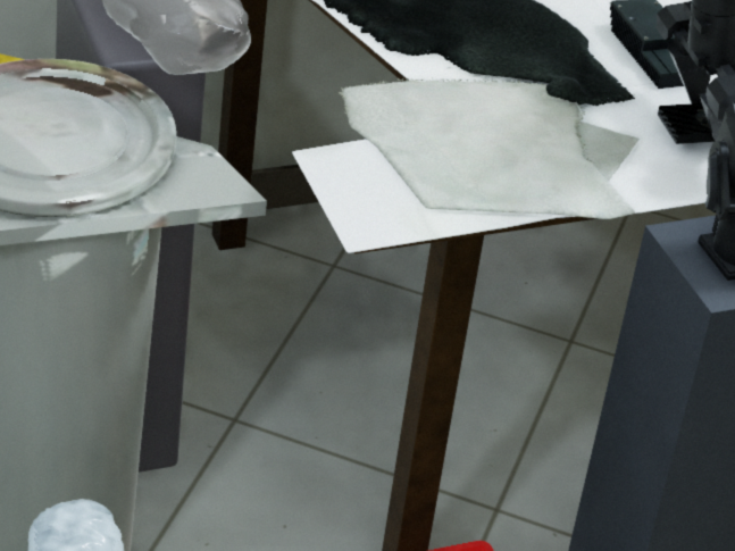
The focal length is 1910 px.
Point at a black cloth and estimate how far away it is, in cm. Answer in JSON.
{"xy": [456, 21], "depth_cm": 222.1}
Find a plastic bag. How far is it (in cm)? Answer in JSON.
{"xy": [206, 10], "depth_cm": 223.3}
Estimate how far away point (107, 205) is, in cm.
206.2
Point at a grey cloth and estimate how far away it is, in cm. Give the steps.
Location: (447, 157)
Edge pixels: (364, 138), (629, 154)
Size in pixels = √((629 - 364)² + (154 - 138)²) = 265 px
True size ≈ 28.4 cm
Distance from the camera = focal length · true size / size in pixels = 1910 · 28.4 / 265 = 204.7 cm
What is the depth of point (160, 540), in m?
2.588
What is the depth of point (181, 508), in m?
2.640
